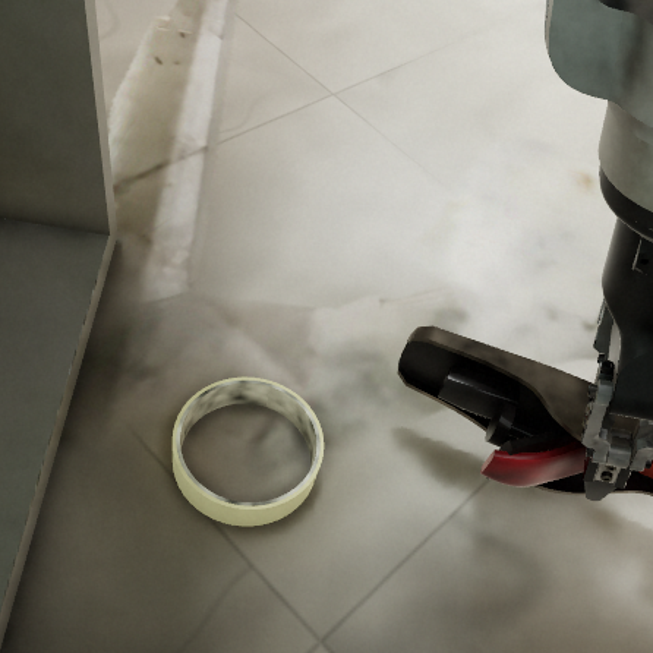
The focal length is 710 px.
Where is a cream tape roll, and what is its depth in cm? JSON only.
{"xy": [214, 505], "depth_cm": 37.1}
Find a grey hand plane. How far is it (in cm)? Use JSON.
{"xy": [514, 387], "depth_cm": 38.0}
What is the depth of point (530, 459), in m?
0.35
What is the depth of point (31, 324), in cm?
40.6
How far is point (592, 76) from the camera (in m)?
0.21
